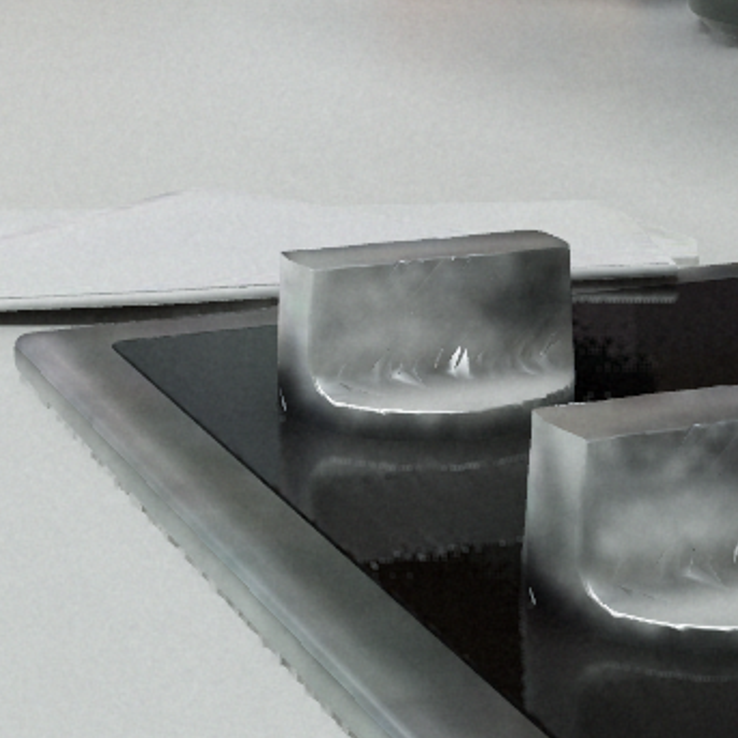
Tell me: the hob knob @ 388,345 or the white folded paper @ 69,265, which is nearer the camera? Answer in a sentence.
Of the hob knob @ 388,345 and the white folded paper @ 69,265, the camera is closer to the hob knob.

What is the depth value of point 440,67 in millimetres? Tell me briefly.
The distance from the camera to point 440,67 is 677 mm.

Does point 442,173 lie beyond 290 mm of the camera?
Yep

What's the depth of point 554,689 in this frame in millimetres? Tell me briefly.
The depth of point 554,689 is 205 mm.

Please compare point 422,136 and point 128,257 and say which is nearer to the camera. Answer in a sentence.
Between point 422,136 and point 128,257, the one closer to the camera is point 128,257.

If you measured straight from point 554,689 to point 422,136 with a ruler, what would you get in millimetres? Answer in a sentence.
Measured in 3D, the distance from point 554,689 to point 422,136 is 358 mm.

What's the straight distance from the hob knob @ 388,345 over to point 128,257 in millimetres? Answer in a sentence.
The distance of the hob knob @ 388,345 from point 128,257 is about 104 mm.

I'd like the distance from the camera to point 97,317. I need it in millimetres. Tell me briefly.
The distance between the lens and point 97,317 is 372 mm.

